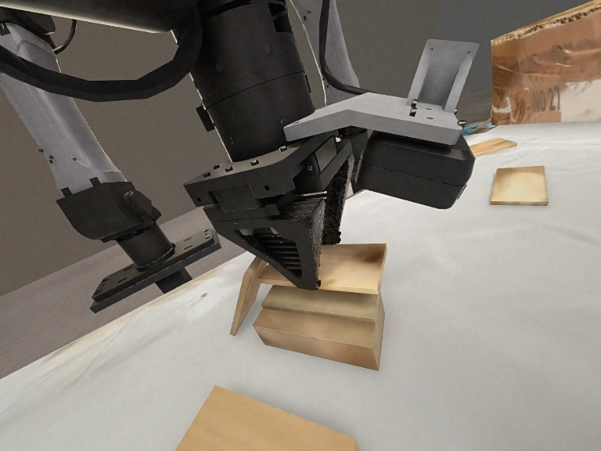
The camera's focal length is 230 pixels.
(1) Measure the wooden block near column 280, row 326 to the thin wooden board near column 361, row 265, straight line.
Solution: Between the wooden block near column 280, row 326 and the thin wooden board near column 361, row 265, the distance is 0.082 m.
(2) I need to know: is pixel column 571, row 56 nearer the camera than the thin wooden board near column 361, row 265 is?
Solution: nope
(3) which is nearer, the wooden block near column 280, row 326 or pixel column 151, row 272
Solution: Of the wooden block near column 280, row 326 and pixel column 151, row 272, the shallower in depth is the wooden block near column 280, row 326.
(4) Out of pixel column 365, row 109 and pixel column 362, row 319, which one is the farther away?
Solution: Of the pair pixel column 365, row 109 and pixel column 362, row 319, the one farther out is pixel column 362, row 319.
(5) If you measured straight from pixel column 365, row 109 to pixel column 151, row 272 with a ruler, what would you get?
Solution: Measured point to point, pixel column 365, row 109 and pixel column 151, row 272 are 0.414 m apart.
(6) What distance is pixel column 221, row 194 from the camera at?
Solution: From the lens, pixel column 221, row 194 is about 0.112 m away.
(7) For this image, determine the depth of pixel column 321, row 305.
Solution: The distance from the camera to pixel column 321, row 305 is 0.180 m.
